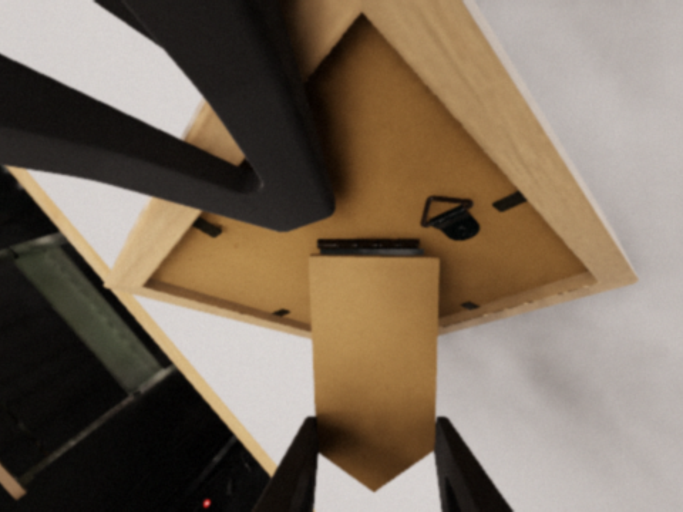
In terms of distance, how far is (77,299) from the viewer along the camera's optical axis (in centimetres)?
142.1

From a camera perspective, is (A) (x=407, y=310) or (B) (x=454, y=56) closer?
(B) (x=454, y=56)

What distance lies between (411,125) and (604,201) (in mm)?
93

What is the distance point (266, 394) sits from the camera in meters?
0.291

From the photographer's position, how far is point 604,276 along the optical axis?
0.087 m

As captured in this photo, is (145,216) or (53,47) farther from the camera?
(53,47)

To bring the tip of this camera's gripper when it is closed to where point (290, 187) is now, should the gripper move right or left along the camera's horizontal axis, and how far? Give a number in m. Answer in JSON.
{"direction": "left", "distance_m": 0.020}

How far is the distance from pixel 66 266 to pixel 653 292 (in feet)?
6.123

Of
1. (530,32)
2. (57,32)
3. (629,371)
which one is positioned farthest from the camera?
(57,32)

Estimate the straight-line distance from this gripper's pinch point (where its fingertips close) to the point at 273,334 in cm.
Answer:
15.5

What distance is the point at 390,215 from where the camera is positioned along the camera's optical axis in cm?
7.4

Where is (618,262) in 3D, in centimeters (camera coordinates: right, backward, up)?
(7.7, -8.0, -0.2)

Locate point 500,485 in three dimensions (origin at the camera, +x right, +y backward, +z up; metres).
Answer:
(0.100, -0.186, -0.143)

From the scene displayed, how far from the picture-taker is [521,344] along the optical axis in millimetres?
140

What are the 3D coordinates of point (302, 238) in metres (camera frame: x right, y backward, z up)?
(-0.010, -0.084, 0.005)

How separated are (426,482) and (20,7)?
1.440 ft

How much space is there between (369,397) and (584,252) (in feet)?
0.240

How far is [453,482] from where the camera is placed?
0.079m

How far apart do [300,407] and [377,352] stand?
21.1 centimetres

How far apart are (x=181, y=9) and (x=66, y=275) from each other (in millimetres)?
1825

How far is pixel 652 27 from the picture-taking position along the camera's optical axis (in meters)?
0.081

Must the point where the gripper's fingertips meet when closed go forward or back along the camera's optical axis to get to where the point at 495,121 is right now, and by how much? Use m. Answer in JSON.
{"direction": "back", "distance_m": 0.055}

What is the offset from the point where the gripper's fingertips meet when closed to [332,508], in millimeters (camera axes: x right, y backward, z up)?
(-20, -225, -207)

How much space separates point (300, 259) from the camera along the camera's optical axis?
0.093 m

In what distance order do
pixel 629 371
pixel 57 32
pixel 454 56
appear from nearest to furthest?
pixel 454 56 < pixel 629 371 < pixel 57 32

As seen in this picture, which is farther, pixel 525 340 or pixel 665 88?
pixel 525 340

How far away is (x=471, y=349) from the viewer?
0.156m
